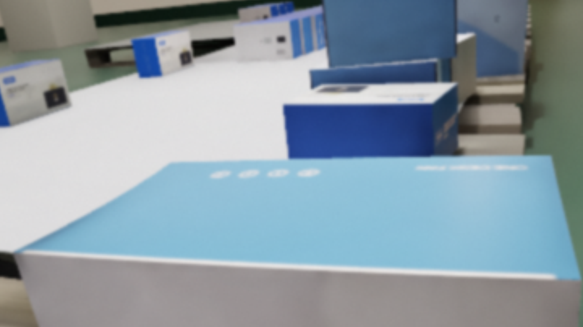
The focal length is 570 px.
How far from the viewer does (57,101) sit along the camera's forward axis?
1154 mm

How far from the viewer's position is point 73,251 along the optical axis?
166 mm

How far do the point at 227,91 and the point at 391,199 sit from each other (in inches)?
39.40

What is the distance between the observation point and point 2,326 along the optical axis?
1.261 feet

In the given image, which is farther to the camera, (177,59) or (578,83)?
(177,59)

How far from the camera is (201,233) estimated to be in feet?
0.556

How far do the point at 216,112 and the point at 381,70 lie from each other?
0.367m

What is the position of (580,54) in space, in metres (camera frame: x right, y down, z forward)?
(0.829, -0.312, 1.647)

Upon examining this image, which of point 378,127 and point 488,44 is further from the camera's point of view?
point 488,44

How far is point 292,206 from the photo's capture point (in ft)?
0.596

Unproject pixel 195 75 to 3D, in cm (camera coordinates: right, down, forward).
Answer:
(-23.6, -21.5, 142.8)

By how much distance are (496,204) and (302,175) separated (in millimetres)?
72

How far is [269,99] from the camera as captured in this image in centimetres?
102.3

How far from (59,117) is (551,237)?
1078mm

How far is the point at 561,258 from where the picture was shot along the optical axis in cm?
13.1

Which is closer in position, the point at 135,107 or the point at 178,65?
the point at 135,107

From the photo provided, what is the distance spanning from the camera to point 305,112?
600 millimetres
